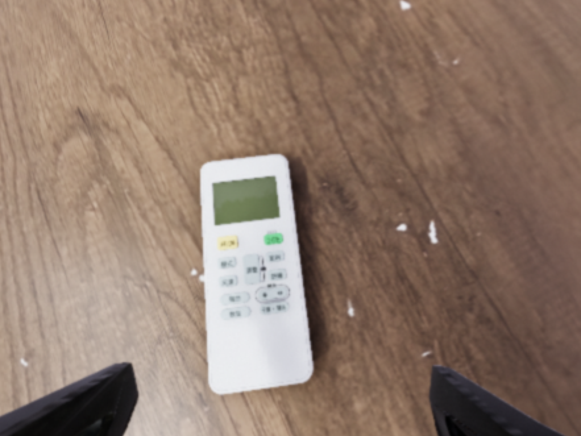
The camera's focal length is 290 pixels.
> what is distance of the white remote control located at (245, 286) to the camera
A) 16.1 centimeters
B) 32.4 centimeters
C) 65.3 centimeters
A
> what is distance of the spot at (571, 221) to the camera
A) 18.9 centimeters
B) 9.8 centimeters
A
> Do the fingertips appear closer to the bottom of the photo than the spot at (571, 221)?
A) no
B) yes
B
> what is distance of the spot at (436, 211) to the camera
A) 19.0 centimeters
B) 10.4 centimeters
A
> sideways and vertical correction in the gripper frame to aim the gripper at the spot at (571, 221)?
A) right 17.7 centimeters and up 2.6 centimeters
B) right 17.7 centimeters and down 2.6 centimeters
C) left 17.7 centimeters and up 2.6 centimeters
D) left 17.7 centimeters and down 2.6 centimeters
A
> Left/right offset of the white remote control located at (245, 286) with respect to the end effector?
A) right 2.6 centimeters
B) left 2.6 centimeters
B
